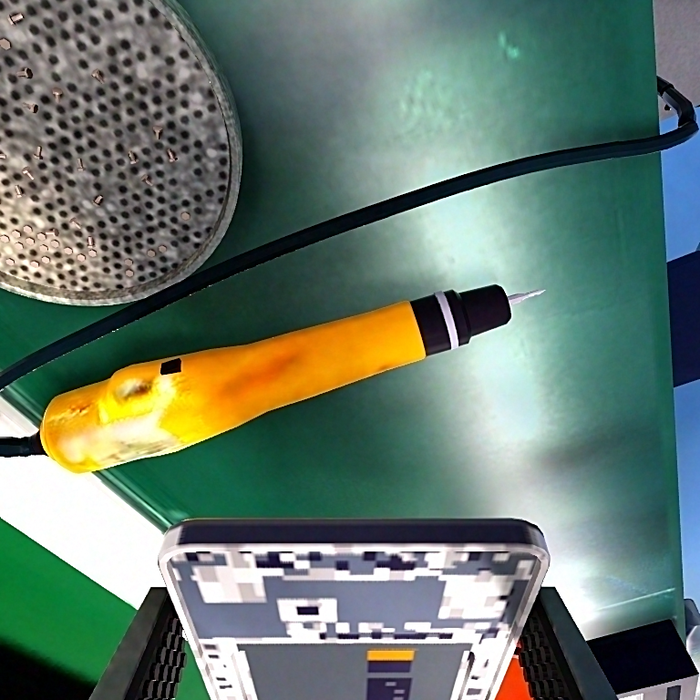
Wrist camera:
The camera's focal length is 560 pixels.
As for the spot at pixel 115,117 and the yellow electric screwdriver at pixel 167,396, the farther away is the yellow electric screwdriver at pixel 167,396.
In this image, the depth of the black screwdriver cord at pixel 319,230 is roughly 0.190 m.
The spot at pixel 657,41 appears at a camera distance of 0.634 m.
The spot at pixel 170,670 appears at a camera distance of 0.123 m.
The camera is separated from the spot at pixel 98,459 by 0.241 m.
The camera's distance to the spot at pixel 438,183 comes out to 0.192 m.
